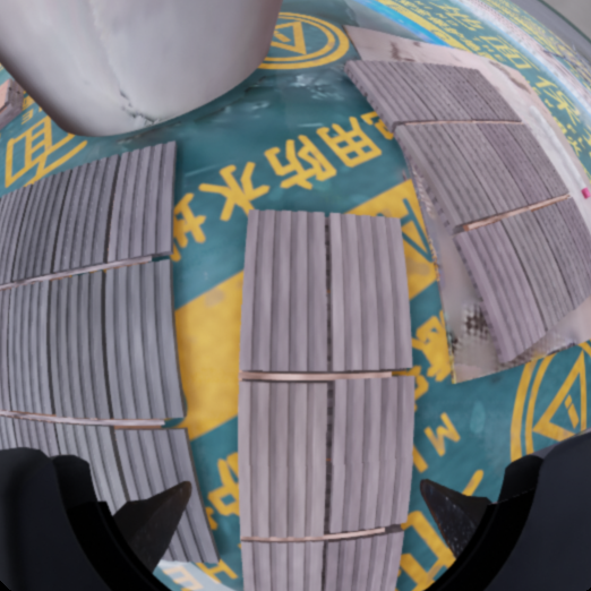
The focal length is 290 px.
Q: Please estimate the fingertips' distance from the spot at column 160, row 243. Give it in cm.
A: 15.8
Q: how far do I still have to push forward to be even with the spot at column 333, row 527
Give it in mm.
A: 17
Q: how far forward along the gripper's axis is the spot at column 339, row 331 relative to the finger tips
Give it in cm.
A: 3.7
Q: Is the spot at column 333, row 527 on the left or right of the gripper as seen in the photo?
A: right
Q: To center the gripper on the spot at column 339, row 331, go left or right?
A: right
